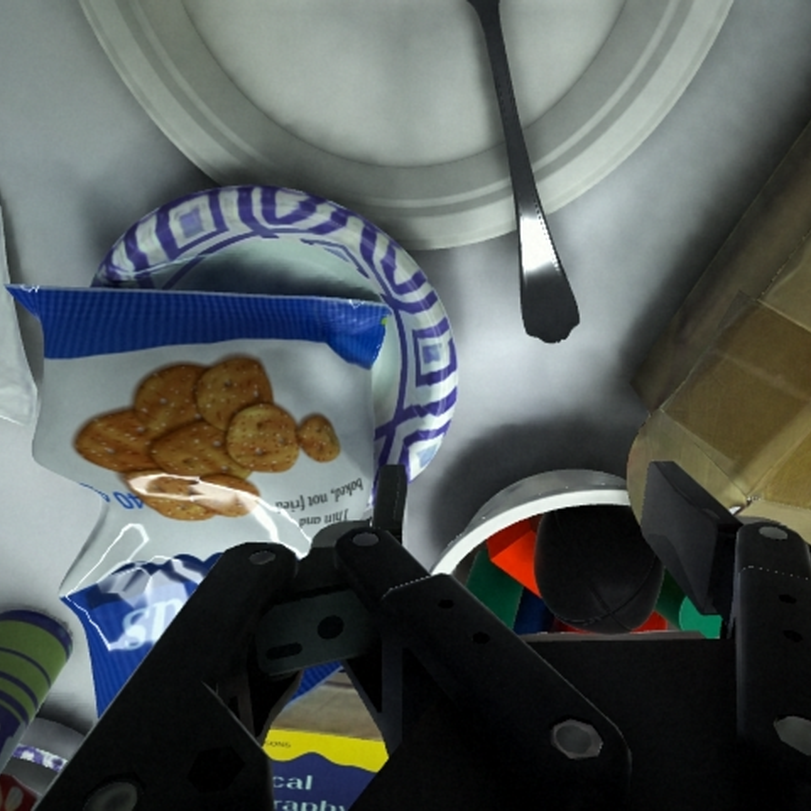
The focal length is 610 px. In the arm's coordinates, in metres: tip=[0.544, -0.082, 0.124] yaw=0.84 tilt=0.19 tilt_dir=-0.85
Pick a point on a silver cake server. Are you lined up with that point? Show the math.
Silver cake server: pixel (548, 325)
Where the gripper would land: (483, 321)
Error right in the image ≈ 0.023 m
Error up in the image ≈ 0.012 m
Image right, in the arm's axes = (cos(yaw), sin(yaw)) = (cos(0.84), sin(0.84)) = (0.667, 0.745)
Image up, in the arm's axes = (-sin(yaw), cos(yaw)) = (-0.745, 0.667)
Move = error right × image right + error up × image up = 0.023 × (0.667, 0.745) + 0.012 × (-0.745, 0.667) = (0.006, 0.025) m
Goal = tip + move = (0.544, -0.082) + (0.006, 0.025) = (0.550, -0.057) m
Distance to move = √(0.006² + 0.025²) = 0.026 m
Lined up (within 0.02 m)? 0.026 ≥ 0.02, so no
